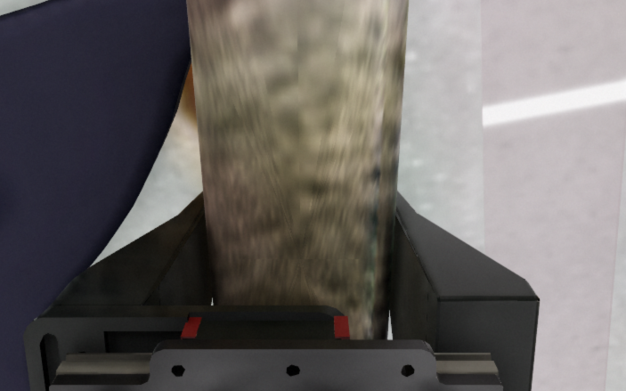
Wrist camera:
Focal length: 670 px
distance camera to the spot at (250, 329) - 0.127 meters.
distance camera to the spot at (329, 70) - 0.154 meters.
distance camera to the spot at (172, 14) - 0.207 meters.
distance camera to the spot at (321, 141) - 0.163 meters.
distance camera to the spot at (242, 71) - 0.154 meters.
